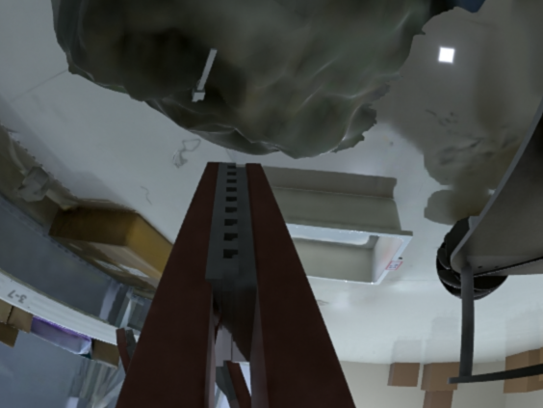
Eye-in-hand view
[request] Please compare the white cable tie located at x=200, y=90 and the large flat carton located at x=125, y=243 and say which is nearer to the camera. Return JSON.
[reply] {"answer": "white cable tie"}
[request] Ranking point x=106, y=362 and point x=227, y=325 by distance from the camera, which comes out farther? Return JSON.
[reply] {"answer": "point x=106, y=362"}
[request] camera to point x=118, y=250 distance pls
In centimeters, please. Return JSON.
[reply] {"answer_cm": 76.8}
[request] Is point x=317, y=125 less than 30 centimetres from the camera? Return JSON.
[reply] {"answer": true}
